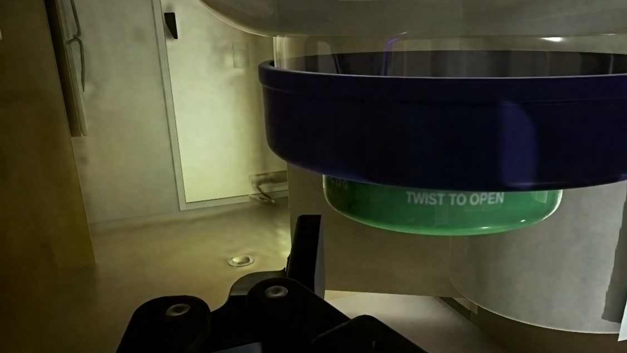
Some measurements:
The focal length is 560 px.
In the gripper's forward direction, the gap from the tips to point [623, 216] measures 74 mm.
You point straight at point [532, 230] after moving 47 mm to the right and 41 mm down.
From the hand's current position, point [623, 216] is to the right.
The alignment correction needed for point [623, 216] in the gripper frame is 83 mm to the right and 30 mm down.
